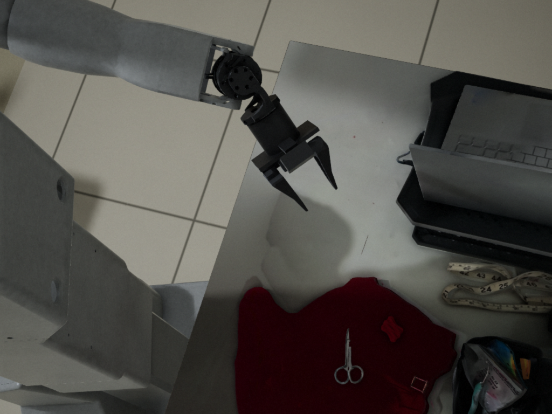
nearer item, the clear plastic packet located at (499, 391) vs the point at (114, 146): the clear plastic packet located at (499, 391)
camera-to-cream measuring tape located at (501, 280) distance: 1.52 m
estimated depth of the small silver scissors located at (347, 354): 1.52 m
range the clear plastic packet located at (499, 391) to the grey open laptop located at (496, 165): 0.34 m
